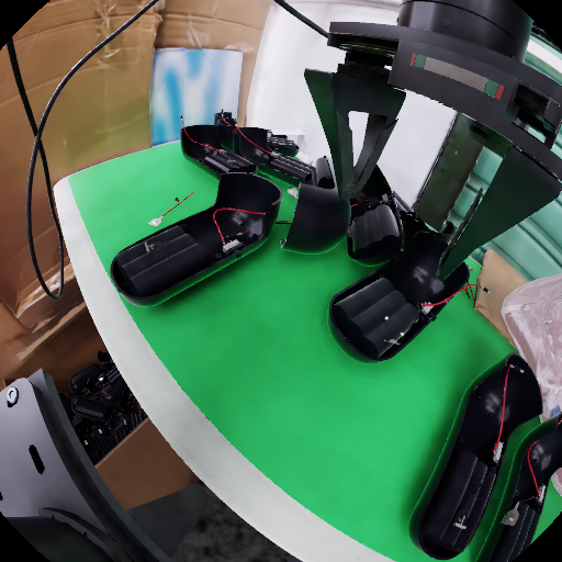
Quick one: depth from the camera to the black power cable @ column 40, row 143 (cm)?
10.7 centimeters.

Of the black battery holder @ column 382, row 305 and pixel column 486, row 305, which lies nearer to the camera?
The black battery holder @ column 382, row 305.

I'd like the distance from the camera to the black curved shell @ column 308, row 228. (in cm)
17.4 centimeters.

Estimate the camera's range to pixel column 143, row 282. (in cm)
13.1 centimeters.

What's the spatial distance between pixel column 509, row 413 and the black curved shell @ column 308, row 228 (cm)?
21.4 centimeters.

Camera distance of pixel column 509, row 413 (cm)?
11.3 centimeters.

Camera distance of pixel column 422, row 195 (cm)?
34.5 centimeters.

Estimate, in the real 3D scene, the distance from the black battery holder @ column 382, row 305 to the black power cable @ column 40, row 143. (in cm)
28.3 centimeters.

